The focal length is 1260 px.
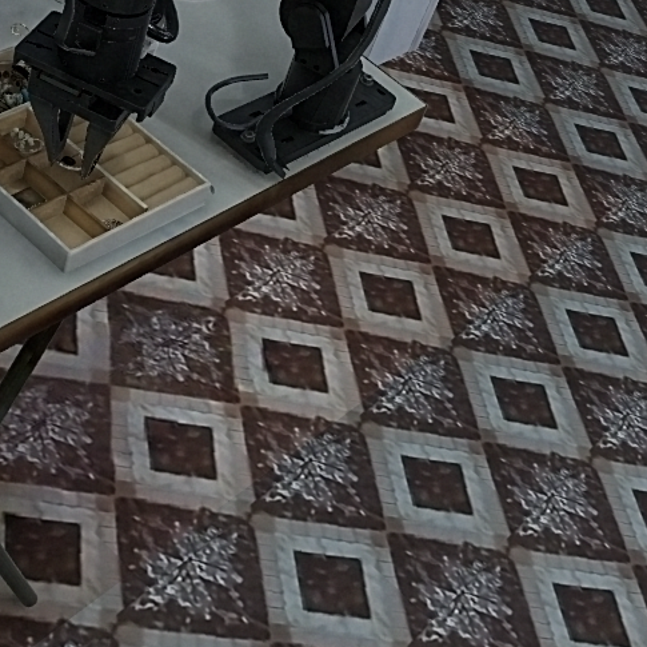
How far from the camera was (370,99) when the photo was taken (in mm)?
1204

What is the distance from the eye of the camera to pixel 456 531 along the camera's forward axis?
189.1cm

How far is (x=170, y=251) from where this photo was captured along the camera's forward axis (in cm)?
101.9

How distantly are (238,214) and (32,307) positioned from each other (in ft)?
0.754

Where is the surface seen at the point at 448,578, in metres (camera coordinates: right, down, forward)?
(0.180, 0.367, 1.826)

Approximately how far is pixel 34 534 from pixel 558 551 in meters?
0.790

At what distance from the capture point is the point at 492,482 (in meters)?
1.983

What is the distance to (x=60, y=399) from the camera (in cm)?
181.7

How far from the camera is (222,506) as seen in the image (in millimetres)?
1782

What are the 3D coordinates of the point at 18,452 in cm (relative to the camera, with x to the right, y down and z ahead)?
(-42.3, 17.9, 173.0)

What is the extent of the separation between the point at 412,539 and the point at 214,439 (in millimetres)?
326

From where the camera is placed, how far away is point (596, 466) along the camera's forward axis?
2.083m

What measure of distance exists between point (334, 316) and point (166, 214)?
1132mm

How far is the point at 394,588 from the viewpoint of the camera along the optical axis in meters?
1.781

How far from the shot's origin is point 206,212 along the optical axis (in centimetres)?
104.3

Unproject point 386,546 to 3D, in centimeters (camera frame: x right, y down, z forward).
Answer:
(9.0, 32.2, 182.9)
